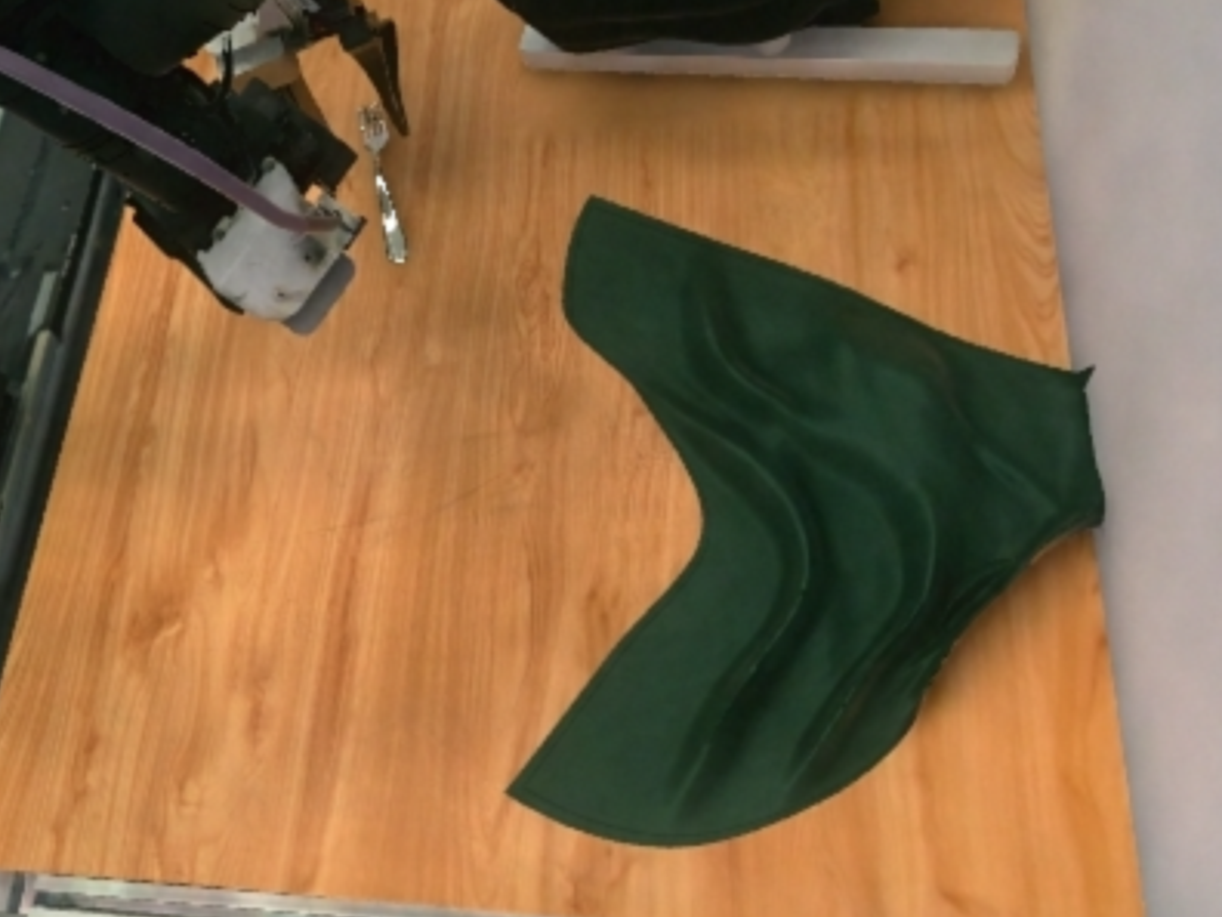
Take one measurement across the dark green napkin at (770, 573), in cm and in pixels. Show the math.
True size: about 35.0 cm
Edge pixels: (677, 849), (865, 296)
Size in pixels = sqrt((865 - 677)^2 + (849 - 296)^2) = 584 px
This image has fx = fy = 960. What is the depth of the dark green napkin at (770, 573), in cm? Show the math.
Depth = focal length * true size / size in pixels = 960 * 35.0 / 584 = 57.5 cm
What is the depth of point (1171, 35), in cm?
40.6
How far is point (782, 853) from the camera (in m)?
0.51
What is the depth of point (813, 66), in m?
0.67
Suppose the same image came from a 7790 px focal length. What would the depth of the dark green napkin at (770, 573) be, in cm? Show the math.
Depth = focal length * true size / size in pixels = 7790 * 35.0 / 584 = 466.9 cm
